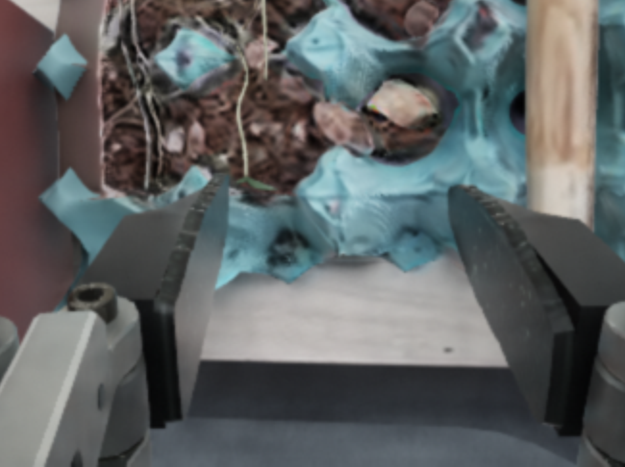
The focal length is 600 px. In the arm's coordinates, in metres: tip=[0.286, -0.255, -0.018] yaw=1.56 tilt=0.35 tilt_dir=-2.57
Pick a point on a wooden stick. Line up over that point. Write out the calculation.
Wooden stick: pixel (550, 24)
Spot straight below the gripper: (368, 175)
Error right in the image ≈ 0.056 m
Error up in the image ≈ 0.047 m
Image right, in the arm's axes = (cos(yaw), sin(yaw)) = (cos(1.56), sin(1.56)) = (0.011, 1.000)
Image up, in the arm's axes = (-sin(yaw), cos(yaw)) = (-1.000, 0.011)
Move = error right × image right + error up × image up = 0.056 × (0.011, 1.000) + 0.047 × (-1.000, 0.011) = (-0.046, 0.057) m
Goal = tip + move = (0.286, -0.255) + (-0.046, 0.057) = (0.240, -0.198) m
Distance to move = √((-0.046)² + 0.057²) = 0.073 m
Lined up before the move (within 0.02 m)? 0.073 ≥ 0.02, so no
